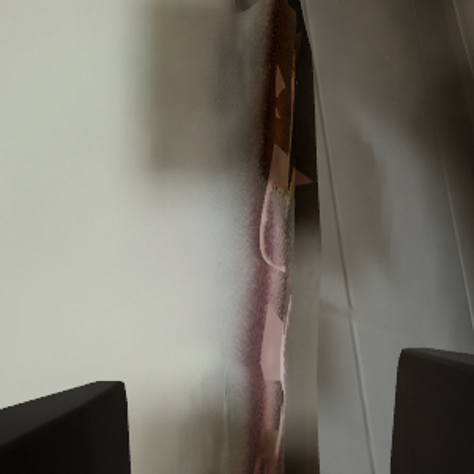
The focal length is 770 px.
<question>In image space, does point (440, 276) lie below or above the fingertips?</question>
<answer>Above.</answer>
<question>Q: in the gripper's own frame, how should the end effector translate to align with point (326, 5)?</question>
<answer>0.039 m to the right, then 0.039 m up.</answer>
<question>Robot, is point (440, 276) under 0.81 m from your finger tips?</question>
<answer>Yes.</answer>
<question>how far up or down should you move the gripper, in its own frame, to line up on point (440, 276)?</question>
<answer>0.106 m down.</answer>
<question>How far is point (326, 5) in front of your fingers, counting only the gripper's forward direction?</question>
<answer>0.317 m.</answer>
